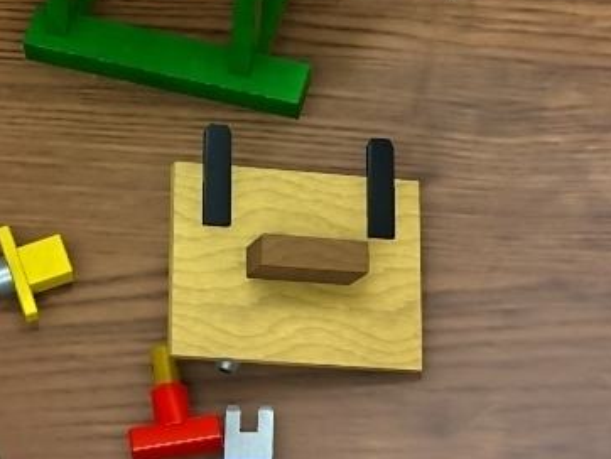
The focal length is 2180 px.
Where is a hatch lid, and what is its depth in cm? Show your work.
Pixel: (313, 297)
Endpoints: (170, 239), (419, 255)
Span in pixels = √((419 − 170)² + (255 − 239)²) = 250 px
Physical span ≈ 10.9 cm
Depth = focal length × physical span / span in pixels = 2180 × 10.9 / 250 = 95.0 cm
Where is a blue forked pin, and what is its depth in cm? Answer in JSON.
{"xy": [247, 449], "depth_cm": 89.9}
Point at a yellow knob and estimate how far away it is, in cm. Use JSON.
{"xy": [21, 280], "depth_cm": 94.0}
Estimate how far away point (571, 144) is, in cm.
97.6
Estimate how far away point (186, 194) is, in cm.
91.1
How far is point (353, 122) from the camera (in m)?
0.990
